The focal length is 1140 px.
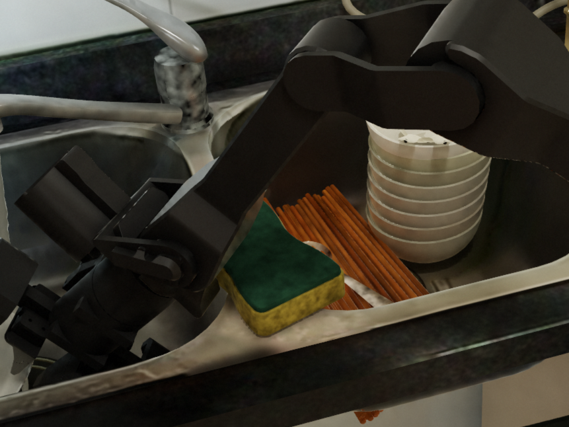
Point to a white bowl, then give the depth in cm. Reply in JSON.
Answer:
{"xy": [468, 172], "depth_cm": 99.9}

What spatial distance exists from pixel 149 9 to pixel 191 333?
297 mm

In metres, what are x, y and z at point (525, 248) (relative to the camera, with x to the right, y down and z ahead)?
(0.225, 0.032, 1.052)

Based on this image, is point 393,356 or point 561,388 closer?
point 393,356

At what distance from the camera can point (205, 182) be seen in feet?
2.355

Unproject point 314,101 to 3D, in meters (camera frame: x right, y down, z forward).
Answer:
(0.017, -0.063, 0.637)

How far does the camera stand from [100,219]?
2.593ft

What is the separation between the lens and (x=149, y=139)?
1064mm

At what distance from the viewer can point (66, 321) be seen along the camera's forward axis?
847mm

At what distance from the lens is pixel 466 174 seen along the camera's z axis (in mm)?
999

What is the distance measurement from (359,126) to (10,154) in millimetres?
338

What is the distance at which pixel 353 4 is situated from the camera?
111.3cm

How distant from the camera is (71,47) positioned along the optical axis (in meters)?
1.080

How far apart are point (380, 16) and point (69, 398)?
0.344 metres

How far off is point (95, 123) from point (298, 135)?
455 millimetres

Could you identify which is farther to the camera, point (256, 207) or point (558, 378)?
point (558, 378)

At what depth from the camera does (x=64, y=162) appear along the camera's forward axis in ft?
2.552
